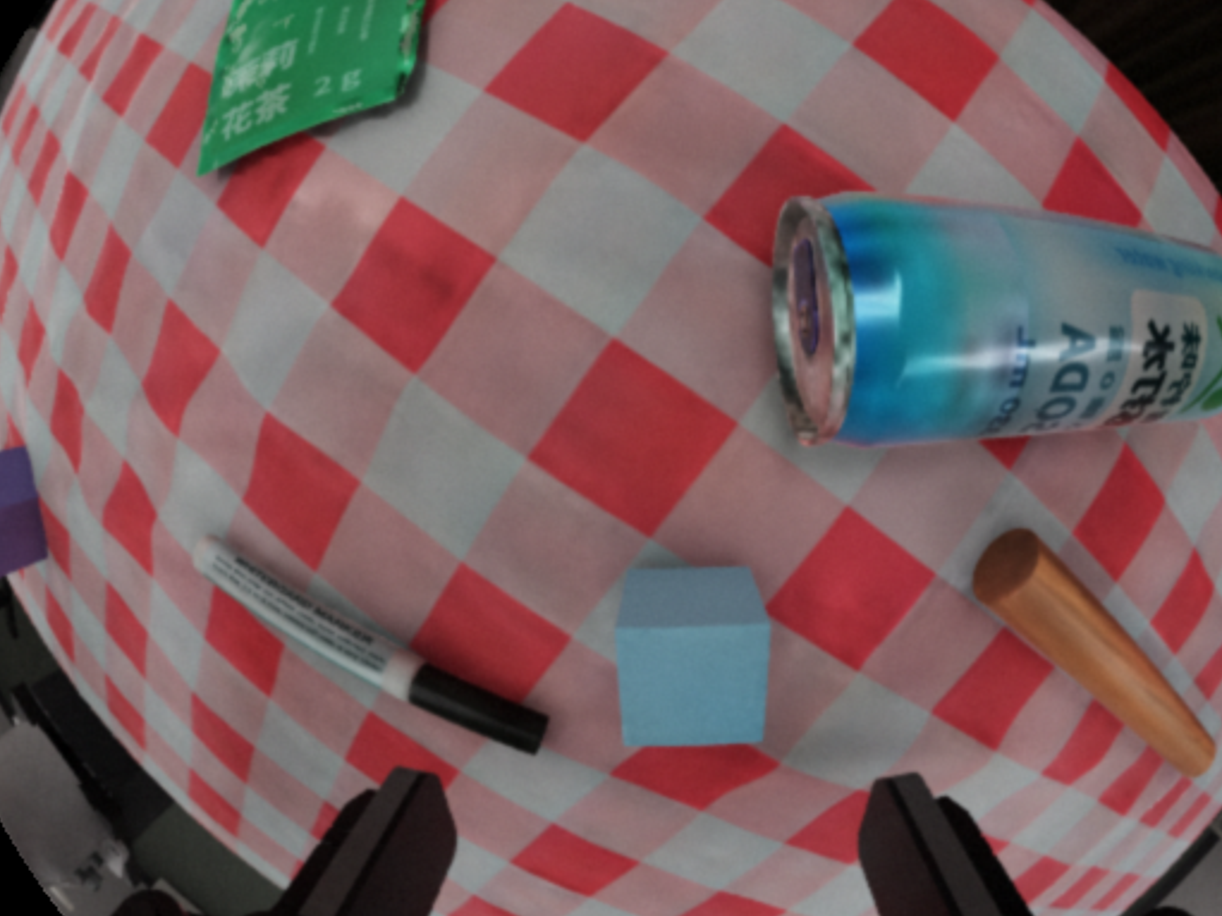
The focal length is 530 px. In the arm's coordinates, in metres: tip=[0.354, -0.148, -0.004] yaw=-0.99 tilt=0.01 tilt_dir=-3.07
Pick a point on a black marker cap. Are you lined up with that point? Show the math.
Black marker cap: pixel (505, 721)
Going straight down, the gripper lands at: (659, 694)
Offset right in the picture: about -0.048 m
Offset up in the picture: about -0.029 m
Picture right, in the arm's axes = (cos(yaw), sin(yaw)) = (cos(-0.99), sin(-0.99)) = (0.549, -0.836)
Picture up, in the arm's axes = (-sin(yaw), cos(yaw)) = (0.836, 0.549)
Move = offset right * picture right + offset up * picture up = -0.048 * (0.549, -0.836) + (-0.029) * (0.836, 0.549) = (-0.051, 0.024) m
Target = tip + move = (0.354, -0.148) + (-0.051, 0.024) = (0.303, -0.124) m
Length of the move = sqrt((-0.051)^2 + 0.024^2) = 0.056 m
Lined up (within 0.02 m)? 0.056 >= 0.02, so no
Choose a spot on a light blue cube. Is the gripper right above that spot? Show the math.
Light blue cube: pixel (685, 651)
Going straight down, the gripper lands at: (659, 694)
Offset right in the picture: about 0.006 m
Offset up in the picture: about 0.013 m
Picture right, in the arm's axes = (cos(yaw), sin(yaw)) = (cos(-0.99), sin(-0.99)) = (0.549, -0.836)
Picture up, in the arm's axes = (-sin(yaw), cos(yaw)) = (0.836, 0.549)
Move = offset right * picture right + offset up * picture up = 0.006 * (0.549, -0.836) + 0.013 * (0.836, 0.549) = (0.014, 0.002) m
Target = tip + move = (0.354, -0.148) + (0.014, 0.002) = (0.368, -0.146) m
Length of the move = sqrt(0.014^2 + 0.002^2) = 0.014 m
Lined up (within 0.02 m)? 0.014 < 0.02, so yes
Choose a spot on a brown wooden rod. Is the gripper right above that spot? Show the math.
Brown wooden rod: pixel (1010, 572)
Going straight down, the gripper lands at: (659, 694)
Offset right in the picture: about 0.103 m
Offset up in the picture: about 0.018 m
Picture right, in the arm's axes = (cos(yaw), sin(yaw)) = (cos(-0.99), sin(-0.99)) = (0.549, -0.836)
Picture up, in the arm's axes = (-sin(yaw), cos(yaw)) = (0.836, 0.549)
Move = offset right * picture right + offset up * picture up = 0.103 * (0.549, -0.836) + 0.018 * (0.836, 0.549) = (0.072, -0.076) m
Target = tip + move = (0.354, -0.148) + (0.072, -0.076) = (0.426, -0.224) m
Length of the move = sqrt(0.072^2 + (-0.076)^2) = 0.105 m
Lined up (within 0.02 m)? 0.105 >= 0.02, so no
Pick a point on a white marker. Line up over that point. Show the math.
White marker: pixel (357, 644)
Going straight down, the gripper lands at: (659, 694)
Offset right in the picture: about -0.097 m
Offset up in the picture: about -0.008 m, after correcting for the viewing angle (in raw pixels, the point is above the landing spot)
Picture right, in the arm's axes = (cos(yaw), sin(yaw)) = (cos(-0.99), sin(-0.99)) = (0.549, -0.836)
Picture up, in the arm's axes = (-sin(yaw), cos(yaw)) = (0.836, 0.549)
Move = offset right * picture right + offset up * picture up = -0.097 * (0.549, -0.836) + (-0.008) * (0.836, 0.549) = (-0.060, 0.077) m
Target = tip + move = (0.354, -0.148) + (-0.060, 0.077) = (0.294, -0.071) m
Length of the move = sqrt((-0.060)^2 + 0.077^2) = 0.098 m
Lined up to begin with (within 0.02 m)? 0.098 >= 0.02, so no
